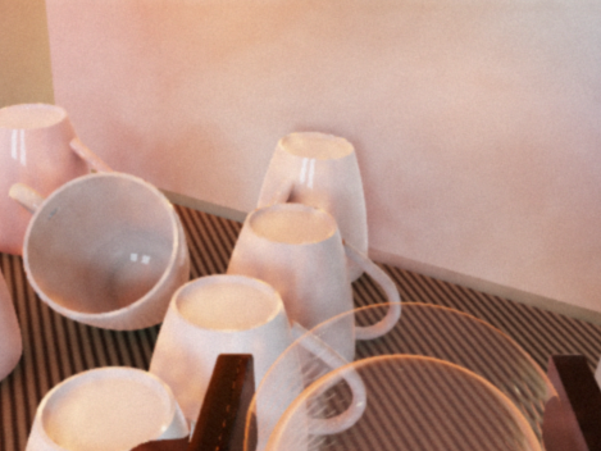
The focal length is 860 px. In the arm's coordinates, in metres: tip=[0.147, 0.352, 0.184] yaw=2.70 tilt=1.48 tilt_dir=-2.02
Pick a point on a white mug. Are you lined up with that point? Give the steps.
White mug: at (115, 270)
Where the gripper would land if lowered straight down: below the picture
Gap right in the picture ≈ -0.140 m
Gap up in the picture ≈ 0.287 m
Picture right, in the arm's axes = (cos(yaw), sin(yaw)) = (cos(2.70), sin(2.70)) = (-0.904, 0.427)
Picture up, in the arm's axes = (-sin(yaw), cos(yaw)) = (-0.427, -0.904)
Move = gap right × picture right + gap up × picture up = -0.140 × (-0.904, 0.427) + 0.287 × (-0.427, -0.904) = (0.004, -0.319) m
Target = tip + move = (0.147, 0.352) + (0.004, -0.319) = (0.151, 0.033) m
Distance to move = √(0.004² + (-0.319)²) = 0.319 m
Lined up (within 0.02 m)? 0.319 ≥ 0.02, so no
